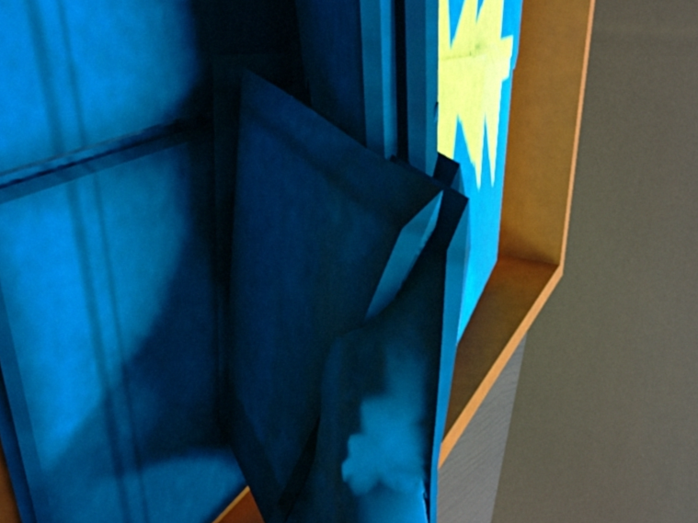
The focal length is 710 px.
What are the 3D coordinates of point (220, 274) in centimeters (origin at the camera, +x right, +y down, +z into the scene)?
(-2.3, 0.2, 13.0)

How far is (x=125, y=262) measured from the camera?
111 mm

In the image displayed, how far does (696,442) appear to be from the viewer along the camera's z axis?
16.57 inches

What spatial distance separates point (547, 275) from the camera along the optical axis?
0.289 m

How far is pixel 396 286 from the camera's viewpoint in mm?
86

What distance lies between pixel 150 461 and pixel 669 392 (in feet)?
1.244

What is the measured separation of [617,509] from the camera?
0.437m

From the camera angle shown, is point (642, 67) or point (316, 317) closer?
point (316, 317)

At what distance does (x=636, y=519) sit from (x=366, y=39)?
430 millimetres

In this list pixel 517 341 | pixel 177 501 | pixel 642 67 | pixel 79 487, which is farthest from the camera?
pixel 642 67

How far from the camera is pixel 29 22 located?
0.089 meters

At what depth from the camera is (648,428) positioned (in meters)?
0.431

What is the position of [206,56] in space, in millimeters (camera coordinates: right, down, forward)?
(-24, -34, 119)

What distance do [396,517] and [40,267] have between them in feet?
0.188

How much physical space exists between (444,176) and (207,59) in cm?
5.0

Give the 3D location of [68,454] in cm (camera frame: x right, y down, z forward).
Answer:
(-4.2, 2.9, 10.8)

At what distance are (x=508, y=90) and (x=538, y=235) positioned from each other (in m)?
0.072

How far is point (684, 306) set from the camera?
425mm

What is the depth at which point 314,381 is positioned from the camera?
0.105m

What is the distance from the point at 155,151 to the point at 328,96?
0.029 m

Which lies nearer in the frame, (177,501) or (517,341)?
(177,501)

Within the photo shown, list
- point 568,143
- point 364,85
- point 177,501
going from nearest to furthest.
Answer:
point 364,85, point 177,501, point 568,143

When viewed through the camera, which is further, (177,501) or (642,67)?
(642,67)
